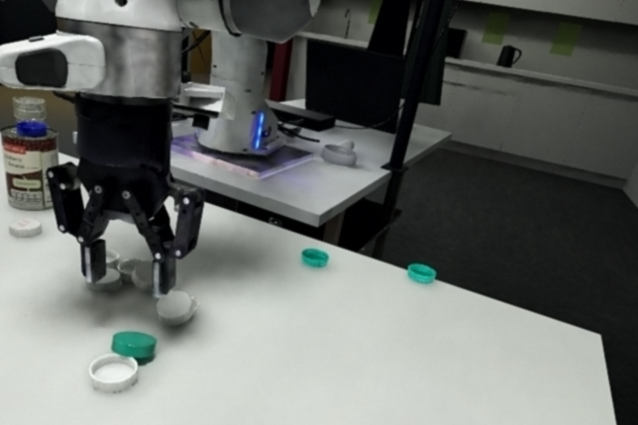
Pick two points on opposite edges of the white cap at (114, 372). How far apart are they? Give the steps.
True size ≈ 4.2 cm
Edges: (90, 372), (136, 372)
Size in the image = 136 - 90 = 46 px
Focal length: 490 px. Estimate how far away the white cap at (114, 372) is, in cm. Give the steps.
Distance = focal length × true size / size in the image = 490 × 4.2 / 46 = 44.7 cm
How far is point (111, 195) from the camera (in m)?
0.41
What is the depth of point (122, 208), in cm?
41.2
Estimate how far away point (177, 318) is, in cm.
51.8
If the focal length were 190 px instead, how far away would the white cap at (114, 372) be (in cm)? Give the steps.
Distance = focal length × true size / size in the image = 190 × 4.2 / 46 = 17.3 cm
